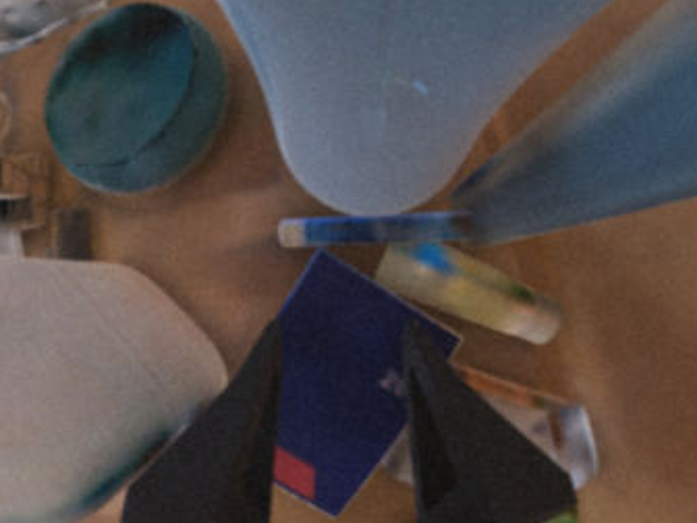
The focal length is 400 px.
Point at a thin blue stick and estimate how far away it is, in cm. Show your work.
Position in the image: (291, 231)
Edges: (278, 234), (472, 224)
Apparent span = sqrt((472 - 278)**2 + (234 - 224)**2) = 194 px
Physical span ~ 7.3 cm
Depth = focal length * physical span / apparent span = 400 * 7.3 / 194 = 15.1 cm
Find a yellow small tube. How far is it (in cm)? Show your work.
Position in the image: (476, 295)
Edges: (447, 310), (468, 255)
Apparent span = sqrt((468 - 447)**2 + (310 - 255)**2) = 59 px
Physical span ~ 2.2 cm
Depth = focal length * physical span / apparent span = 400 * 2.2 / 59 = 14.9 cm
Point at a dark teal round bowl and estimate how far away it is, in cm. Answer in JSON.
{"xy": [196, 146], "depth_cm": 15.7}
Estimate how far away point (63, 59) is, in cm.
14.9
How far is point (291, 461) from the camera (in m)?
0.131
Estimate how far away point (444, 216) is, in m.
0.140
